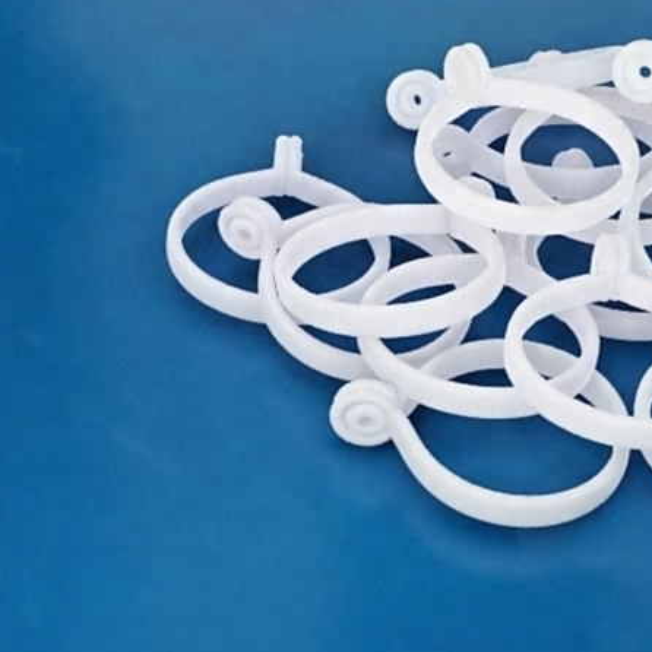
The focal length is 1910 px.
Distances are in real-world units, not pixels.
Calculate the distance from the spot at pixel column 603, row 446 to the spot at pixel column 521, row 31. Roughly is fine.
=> 6 inches
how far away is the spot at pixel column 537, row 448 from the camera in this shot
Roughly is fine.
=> 14 inches
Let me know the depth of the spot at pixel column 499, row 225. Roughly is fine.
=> 15 inches
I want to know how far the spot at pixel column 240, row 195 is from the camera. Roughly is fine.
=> 16 inches
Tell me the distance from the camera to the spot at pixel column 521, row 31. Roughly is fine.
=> 18 inches
